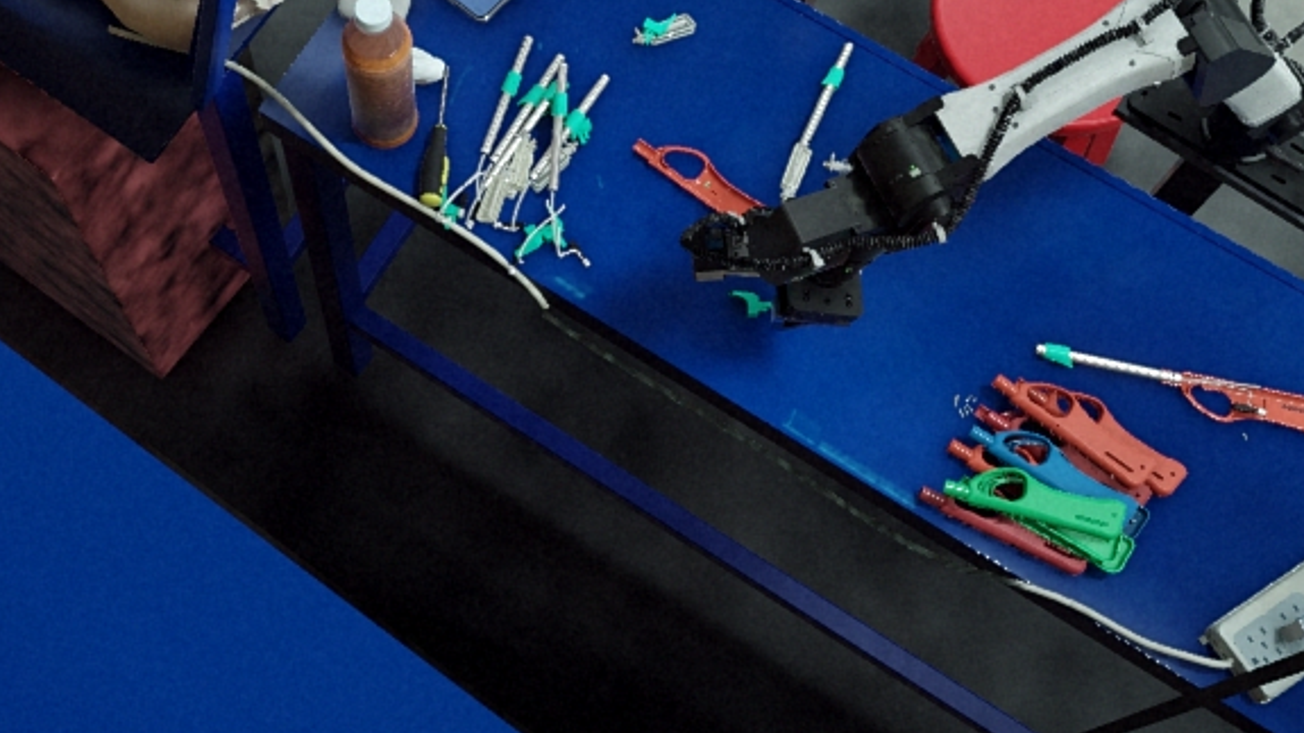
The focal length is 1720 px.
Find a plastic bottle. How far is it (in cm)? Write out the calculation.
Pixel: (384, 112)
Endpoints: (347, 85), (414, 77)
Span in the image = sqrt((414 - 347)**2 + (85 - 77)**2) = 67 px
Actual span ~ 6.0 cm
Distance = focal length * actual span / span in the image = 1720 * 6.0 / 67 = 154.0 cm
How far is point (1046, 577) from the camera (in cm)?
149.1
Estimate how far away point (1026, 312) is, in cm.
158.2
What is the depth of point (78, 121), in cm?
174.7
